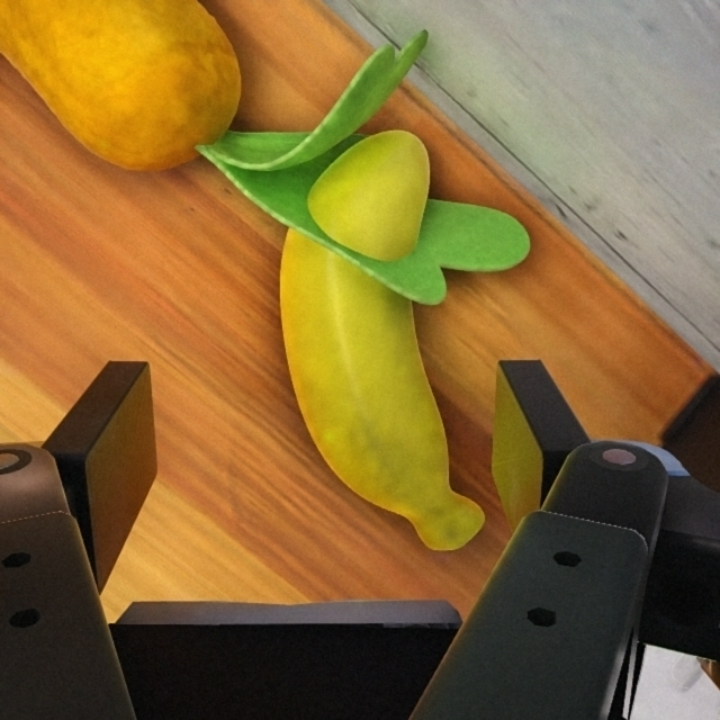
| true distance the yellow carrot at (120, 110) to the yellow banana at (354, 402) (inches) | 2.9 |
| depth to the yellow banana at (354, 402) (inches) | 7.0 |
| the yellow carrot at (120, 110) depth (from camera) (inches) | 6.4 |
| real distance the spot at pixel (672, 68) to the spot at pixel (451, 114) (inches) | 3.2 |
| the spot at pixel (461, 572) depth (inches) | 8.6 |
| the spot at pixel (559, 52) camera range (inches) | 5.8 |
